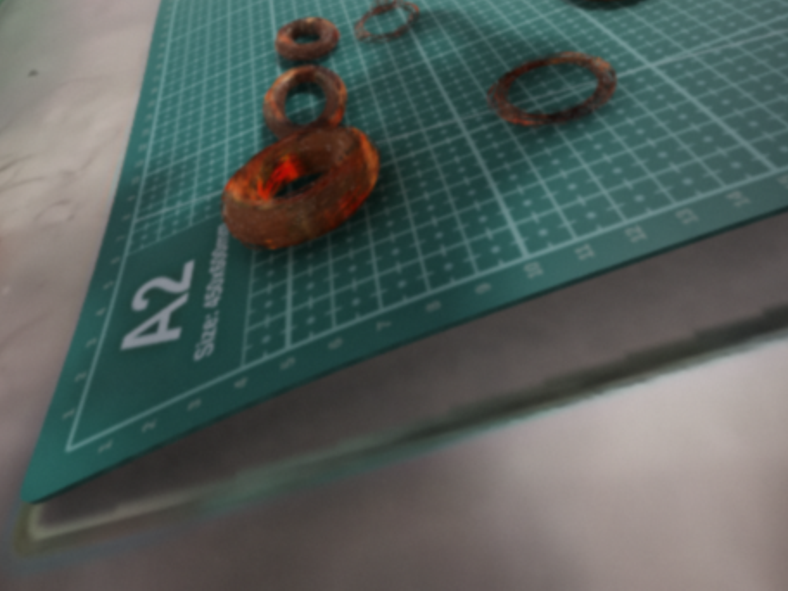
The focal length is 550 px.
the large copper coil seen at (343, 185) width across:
0.04m
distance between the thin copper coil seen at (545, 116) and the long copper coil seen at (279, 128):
0.08m
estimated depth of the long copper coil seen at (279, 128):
0.17m
